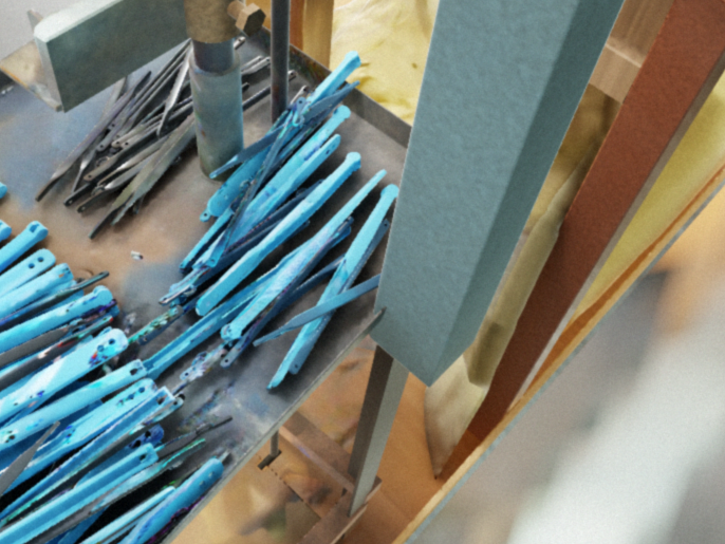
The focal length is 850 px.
**From the viewpoint of this shot, is the blue strip at pixel [340, 225] under 10 in away?**
no

**Estimate the distance that separates the surface at [265, 110] and the blue strip at pixel [340, 225]. Tell me briefly.**
Roughly 4.1 in.

**Estimate the distance from the camera to the surface at [265, 110]. Answer in a sentence.**
The camera is 21.2 in from the surface at [265, 110].

**does the surface at [8, 210] exceed 8 in in distance from the camera**
yes

**Check: the surface at [627, 205] nearer than 40 in to camera?**
yes

**Please report the distance between the lens and the surface at [454, 435]. Tell me briefly.**
Close to 40.5 in.

